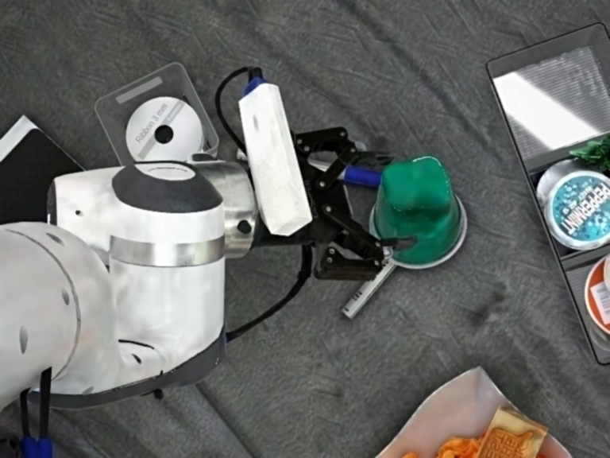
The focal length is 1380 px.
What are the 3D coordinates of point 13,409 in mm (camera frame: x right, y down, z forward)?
(-306, 190, 1449)

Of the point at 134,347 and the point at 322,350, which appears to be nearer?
the point at 134,347

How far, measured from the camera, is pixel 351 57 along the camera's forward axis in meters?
1.485

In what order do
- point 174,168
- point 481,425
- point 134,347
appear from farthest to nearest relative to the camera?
point 481,425 → point 174,168 → point 134,347

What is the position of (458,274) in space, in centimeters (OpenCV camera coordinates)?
(16.1, 4.8, 144.0)

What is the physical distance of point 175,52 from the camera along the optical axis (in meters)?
1.496

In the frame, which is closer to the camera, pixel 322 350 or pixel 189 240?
pixel 189 240

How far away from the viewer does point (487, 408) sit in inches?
54.73

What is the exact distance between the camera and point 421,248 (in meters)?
1.392

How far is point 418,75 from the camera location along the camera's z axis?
1478 millimetres

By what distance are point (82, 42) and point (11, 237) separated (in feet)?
2.190

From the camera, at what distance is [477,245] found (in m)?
1.442

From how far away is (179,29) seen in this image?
4.938ft

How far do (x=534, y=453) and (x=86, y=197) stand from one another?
51.0 centimetres

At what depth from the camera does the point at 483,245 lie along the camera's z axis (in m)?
1.442

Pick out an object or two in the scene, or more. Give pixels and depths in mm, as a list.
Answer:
- green gift bow (602,149): 1401 mm
- green cup (405,190): 1336 mm
- pen (365,288): 1429 mm

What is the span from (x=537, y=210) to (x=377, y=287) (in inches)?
7.29

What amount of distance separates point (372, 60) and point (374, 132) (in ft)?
0.266
